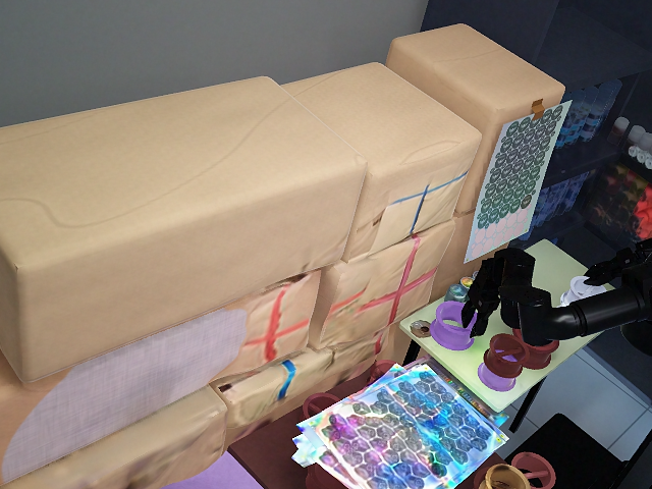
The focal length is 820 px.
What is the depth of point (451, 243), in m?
2.473
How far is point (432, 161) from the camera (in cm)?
205.1
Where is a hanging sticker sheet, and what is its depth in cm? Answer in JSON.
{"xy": [521, 136], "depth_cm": 228.9}
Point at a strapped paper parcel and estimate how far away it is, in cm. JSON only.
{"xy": [403, 263], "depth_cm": 225.8}
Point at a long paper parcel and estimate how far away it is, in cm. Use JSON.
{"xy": [40, 271], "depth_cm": 143.8}
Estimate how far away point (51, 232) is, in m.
1.483
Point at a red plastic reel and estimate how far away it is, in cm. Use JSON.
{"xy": [535, 460], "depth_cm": 227.9}
